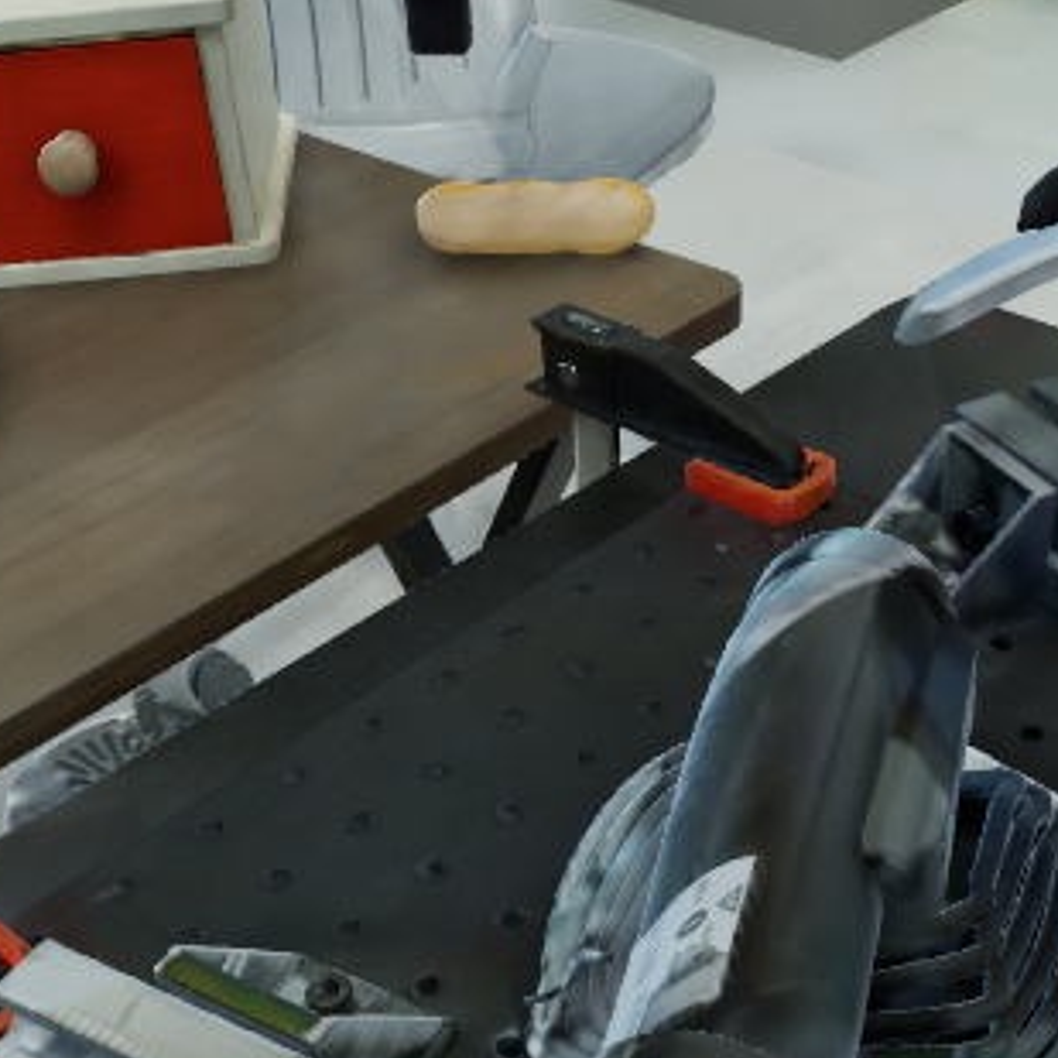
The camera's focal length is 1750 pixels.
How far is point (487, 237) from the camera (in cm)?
71.7
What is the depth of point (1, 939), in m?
0.378
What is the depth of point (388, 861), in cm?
40.3
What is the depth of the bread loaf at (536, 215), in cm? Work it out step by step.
Physical size ≈ 9.8 cm
Endpoints: (418, 215), (657, 215)
Size in pixels = 657 - 418 = 239 px
Distance from the camera = focal length * physical size / size in pixels = 1750 * 9.8 / 239 = 71.8 cm
